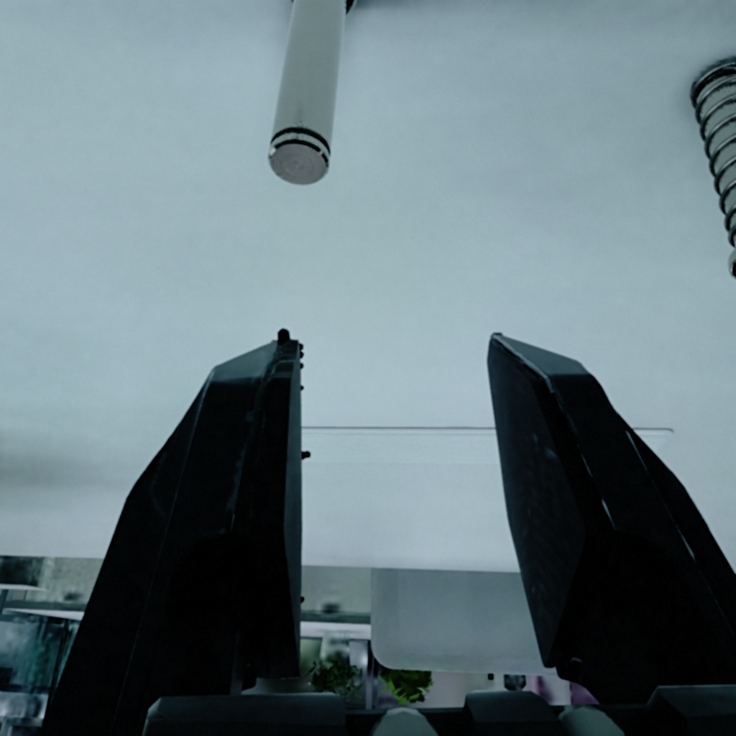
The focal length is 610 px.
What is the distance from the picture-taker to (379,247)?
0.767ft

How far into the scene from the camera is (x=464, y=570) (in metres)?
0.951

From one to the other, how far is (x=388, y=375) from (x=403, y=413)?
0.182 feet

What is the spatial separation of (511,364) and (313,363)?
0.242 m

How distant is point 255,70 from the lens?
0.547 ft

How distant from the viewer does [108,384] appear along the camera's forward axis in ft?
1.198

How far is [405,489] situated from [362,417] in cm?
17.1

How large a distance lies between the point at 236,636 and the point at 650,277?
230mm

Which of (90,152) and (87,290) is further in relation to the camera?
(87,290)

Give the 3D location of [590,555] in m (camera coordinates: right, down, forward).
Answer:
(0.022, 0.019, 0.061)

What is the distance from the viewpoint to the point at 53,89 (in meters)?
0.175

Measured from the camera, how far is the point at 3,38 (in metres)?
0.162

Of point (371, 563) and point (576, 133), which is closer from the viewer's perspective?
point (576, 133)

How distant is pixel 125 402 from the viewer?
1.282 ft

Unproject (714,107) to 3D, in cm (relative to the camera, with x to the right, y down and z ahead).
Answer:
(8.7, -6.6, 15.3)

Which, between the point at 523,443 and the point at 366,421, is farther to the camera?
the point at 366,421

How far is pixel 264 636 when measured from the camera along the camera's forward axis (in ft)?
0.224
